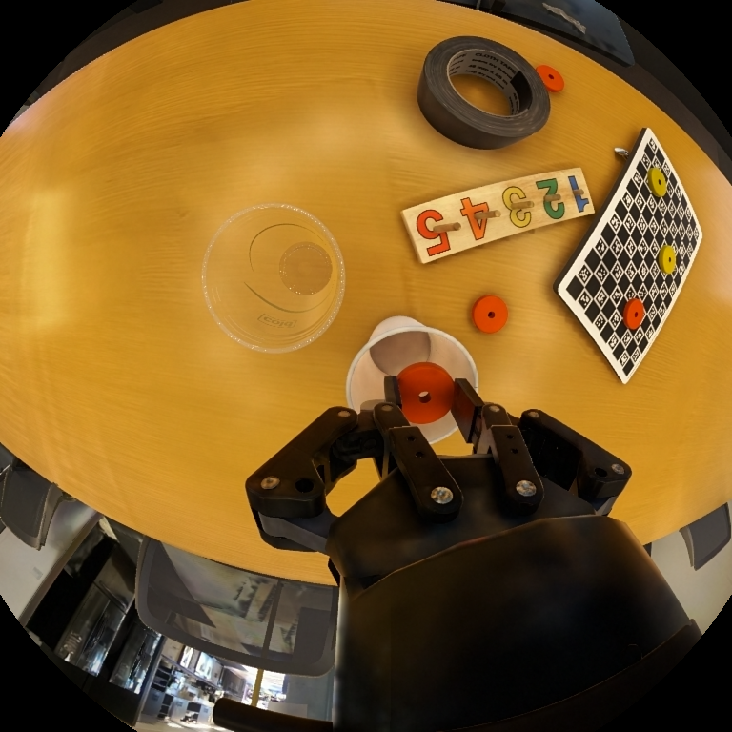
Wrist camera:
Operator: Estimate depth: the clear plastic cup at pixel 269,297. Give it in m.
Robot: Maybe 0.238 meters.
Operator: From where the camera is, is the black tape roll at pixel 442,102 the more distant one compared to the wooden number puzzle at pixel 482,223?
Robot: No
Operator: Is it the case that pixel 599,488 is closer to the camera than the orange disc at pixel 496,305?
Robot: Yes
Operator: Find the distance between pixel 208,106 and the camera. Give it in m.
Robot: Roughly 0.200 meters.
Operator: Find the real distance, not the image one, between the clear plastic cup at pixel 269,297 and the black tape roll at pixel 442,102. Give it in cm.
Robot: 22.4 centimeters
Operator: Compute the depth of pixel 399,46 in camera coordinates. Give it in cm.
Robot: Approximately 17.7 centimeters.
